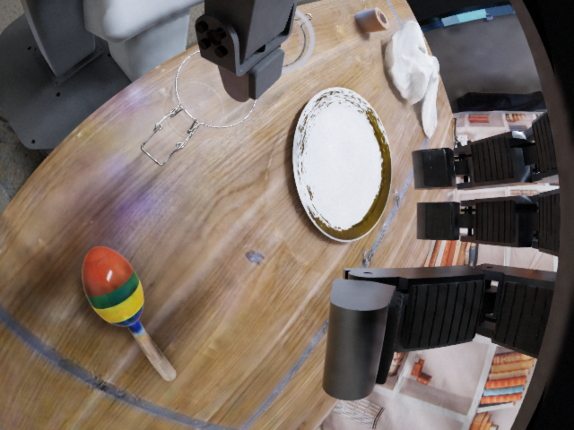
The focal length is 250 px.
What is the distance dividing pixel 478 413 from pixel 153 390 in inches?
24.30

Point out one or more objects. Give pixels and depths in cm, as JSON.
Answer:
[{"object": "tape roll", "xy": [365, 22], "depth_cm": 39.4}, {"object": "white cloth", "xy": [404, 45], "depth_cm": 44.2}, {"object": "clear jar", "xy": [196, 118], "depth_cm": 18.2}, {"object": "white plate", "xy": [360, 168], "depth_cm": 43.1}]

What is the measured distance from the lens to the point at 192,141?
254 millimetres

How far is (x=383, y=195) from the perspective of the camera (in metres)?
0.467

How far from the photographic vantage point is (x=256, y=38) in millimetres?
63

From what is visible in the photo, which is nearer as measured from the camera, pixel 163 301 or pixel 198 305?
pixel 163 301

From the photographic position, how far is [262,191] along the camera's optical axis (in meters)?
0.315

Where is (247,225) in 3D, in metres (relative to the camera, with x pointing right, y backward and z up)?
(-0.050, -0.306, -0.013)

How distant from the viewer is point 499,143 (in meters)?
0.085

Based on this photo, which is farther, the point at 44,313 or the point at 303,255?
the point at 303,255

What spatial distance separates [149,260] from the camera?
23.5cm

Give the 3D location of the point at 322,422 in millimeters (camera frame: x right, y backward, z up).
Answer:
(89, -465, -523)

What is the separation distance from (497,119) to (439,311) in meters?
1.285

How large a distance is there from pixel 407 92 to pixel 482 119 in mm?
749

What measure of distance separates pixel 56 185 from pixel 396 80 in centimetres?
63.1

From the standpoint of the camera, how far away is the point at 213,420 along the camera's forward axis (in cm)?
28.8

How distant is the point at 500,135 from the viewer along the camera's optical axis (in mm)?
84

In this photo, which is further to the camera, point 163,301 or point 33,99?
point 33,99
